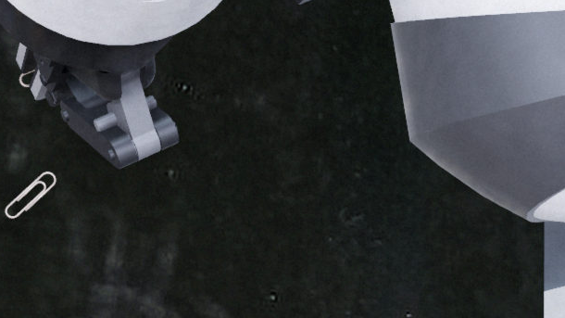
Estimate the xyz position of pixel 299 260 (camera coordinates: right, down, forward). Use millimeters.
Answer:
(8, 49, 593)

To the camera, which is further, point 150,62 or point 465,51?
point 150,62

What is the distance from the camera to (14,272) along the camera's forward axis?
0.556 m

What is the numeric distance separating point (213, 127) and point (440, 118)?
327 millimetres

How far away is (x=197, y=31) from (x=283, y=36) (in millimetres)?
44

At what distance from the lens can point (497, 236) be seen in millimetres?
623

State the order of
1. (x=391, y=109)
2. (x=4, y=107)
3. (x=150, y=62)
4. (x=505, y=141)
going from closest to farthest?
1. (x=505, y=141)
2. (x=150, y=62)
3. (x=4, y=107)
4. (x=391, y=109)

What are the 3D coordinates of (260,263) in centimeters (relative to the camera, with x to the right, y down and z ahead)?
(-1.0, 4.9, 58.8)

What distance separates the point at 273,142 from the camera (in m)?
0.603

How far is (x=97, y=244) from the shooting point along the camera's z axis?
56.9 centimetres

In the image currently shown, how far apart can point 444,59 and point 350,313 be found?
334 mm

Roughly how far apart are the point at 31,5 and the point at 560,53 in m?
0.161

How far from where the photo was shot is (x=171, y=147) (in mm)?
589

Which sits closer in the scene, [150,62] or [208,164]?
[150,62]

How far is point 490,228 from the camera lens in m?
0.623

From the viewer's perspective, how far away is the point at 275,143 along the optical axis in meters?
0.603

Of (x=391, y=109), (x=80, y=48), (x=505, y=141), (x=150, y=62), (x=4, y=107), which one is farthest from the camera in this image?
(x=391, y=109)

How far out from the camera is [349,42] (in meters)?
0.625

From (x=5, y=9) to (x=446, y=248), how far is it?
29.6 cm

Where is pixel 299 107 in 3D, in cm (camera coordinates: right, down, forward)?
(0.8, -2.5, 61.0)

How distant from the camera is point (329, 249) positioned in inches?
23.55

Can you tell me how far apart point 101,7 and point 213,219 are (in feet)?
0.856
